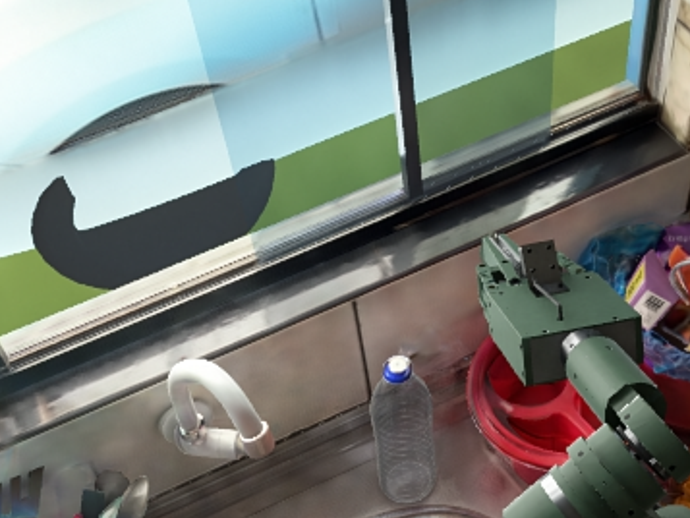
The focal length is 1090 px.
Prompt: What depth would a depth sensor at the camera report for the white tap at (x=256, y=439)? No need to be exact.
Response: 87 centimeters

Prompt: What depth would a depth sensor at the camera report for the surface at (x=631, y=263)? No need to be exact.
Response: 116 centimeters

Prompt: What depth would a depth sensor at the camera report for the surface at (x=598, y=316)? No need to be exact.
Response: 82 centimeters

Prompt: What depth would a depth sensor at the camera report for the surface at (x=163, y=503)? No need to be exact.
Response: 119 centimeters

